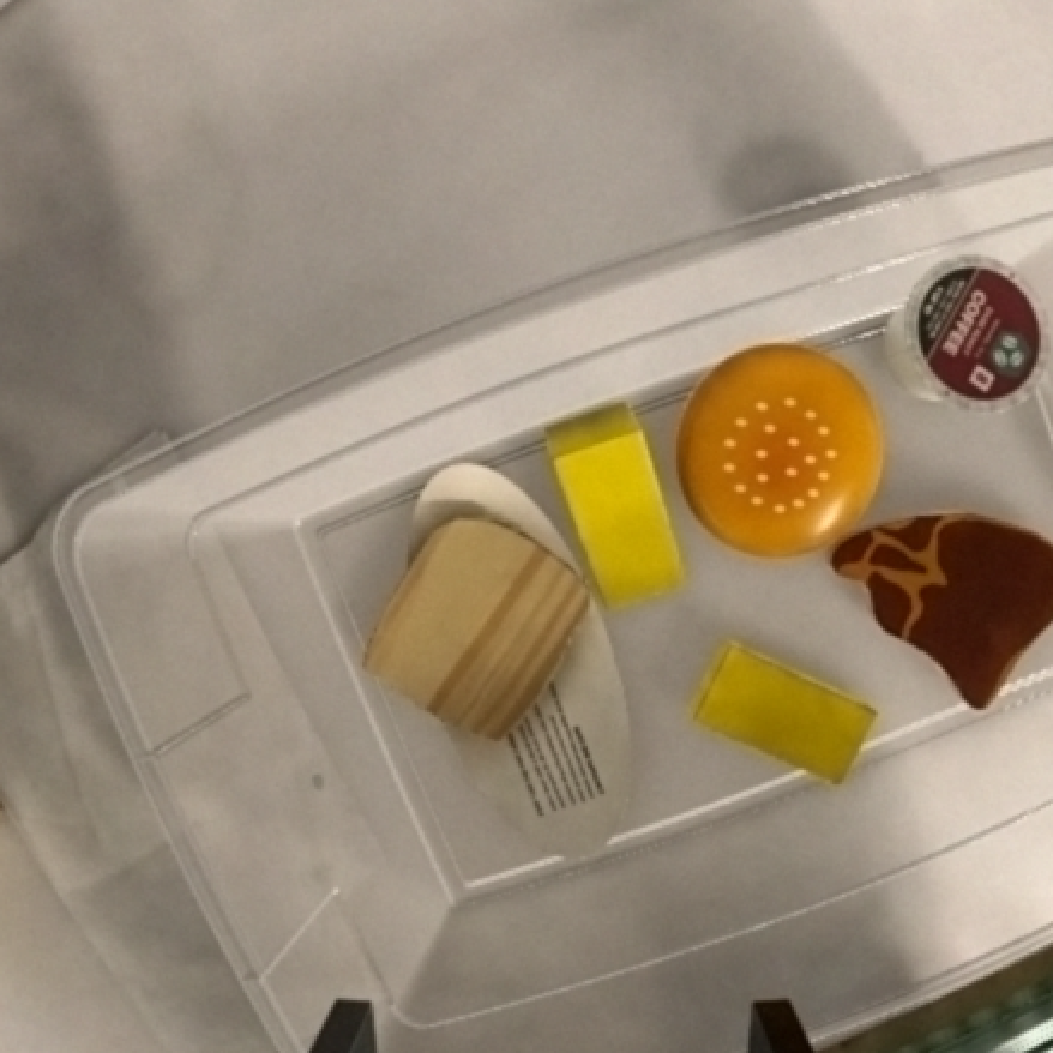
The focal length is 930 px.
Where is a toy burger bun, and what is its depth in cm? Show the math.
Position in the image: (804, 459)
Opposite edges: (778, 343), (778, 558)
Size in the image = 558 - 343 = 215 px
Physical size ≈ 7.1 cm
Depth = focal length × physical size / size in the image = 930 × 7.1 / 215 = 30.7 cm
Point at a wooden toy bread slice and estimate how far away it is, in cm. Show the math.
Position in the image: (430, 646)
Opposite edges: (429, 712), (529, 536)
Size in the image = √((529 - 429)² + (712 - 536)²) = 202 px
Physical size ≈ 6.9 cm
Depth = focal length × physical size / size in the image = 930 × 6.9 / 202 = 31.8 cm
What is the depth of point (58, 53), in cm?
29.2
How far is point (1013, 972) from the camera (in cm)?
47.6
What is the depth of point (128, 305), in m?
0.308
